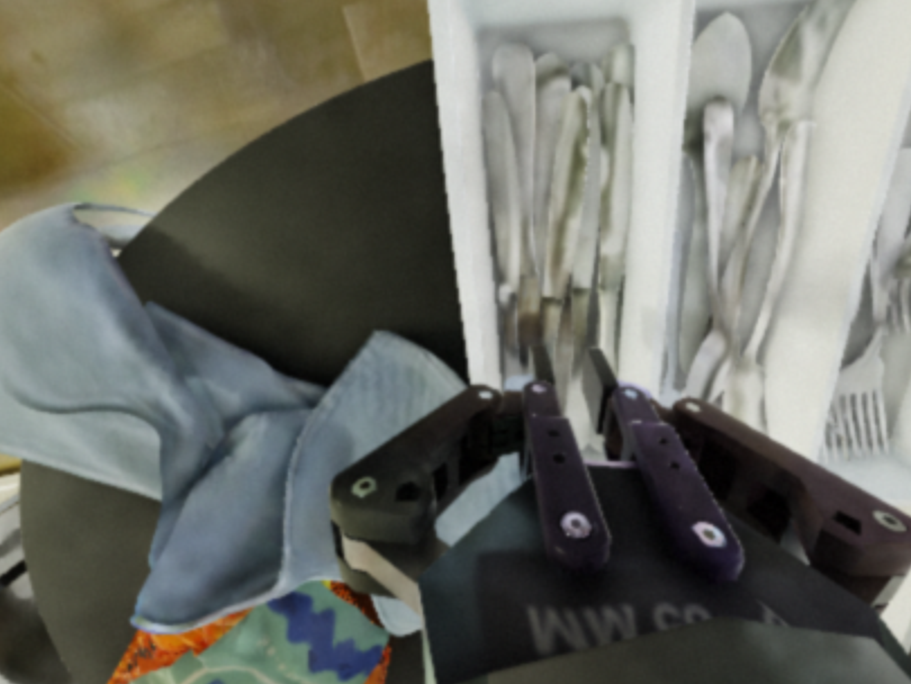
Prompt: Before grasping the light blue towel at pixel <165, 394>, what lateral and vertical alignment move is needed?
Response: It needs 22 centimetres to the left and 3 centimetres down.

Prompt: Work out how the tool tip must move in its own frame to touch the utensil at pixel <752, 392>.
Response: It needs 13 centimetres to the right, 5 centimetres down and 5 centimetres forward.

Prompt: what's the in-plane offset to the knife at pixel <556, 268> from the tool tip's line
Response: You'd go 0 centimetres to the left and 4 centimetres up.

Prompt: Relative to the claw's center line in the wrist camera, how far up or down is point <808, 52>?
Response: 14 centimetres up in the tool frame.

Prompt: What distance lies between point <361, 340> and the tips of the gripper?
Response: It measures 14 centimetres.

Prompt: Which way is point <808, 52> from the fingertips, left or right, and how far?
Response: It's 12 centimetres to the right.

